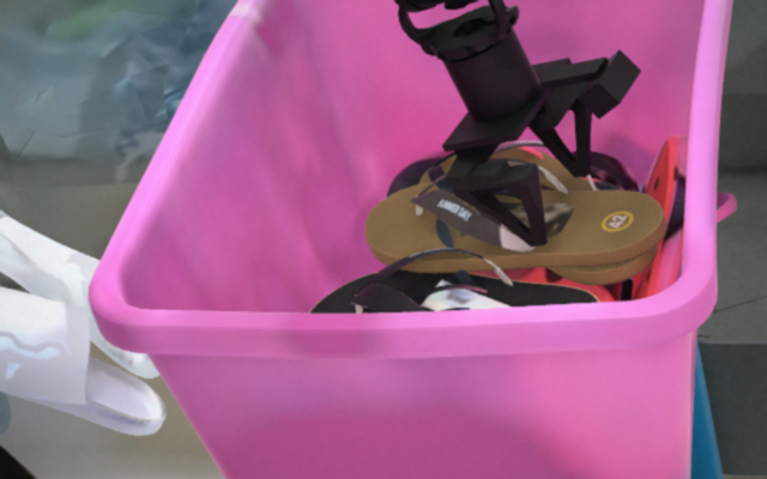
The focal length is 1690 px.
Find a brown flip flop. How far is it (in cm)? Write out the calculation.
Location: (628, 270)
Edge pixels: (564, 278), (652, 260)
Apparent span = sqrt((652 - 564)^2 + (278 - 260)^2) = 90 px
True span ≈ 6.9 cm
Distance = focal length * true span / apparent span = 1690 * 6.9 / 90 = 129.6 cm
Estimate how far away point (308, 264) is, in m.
1.415
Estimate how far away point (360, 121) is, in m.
1.528
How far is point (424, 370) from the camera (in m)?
1.052
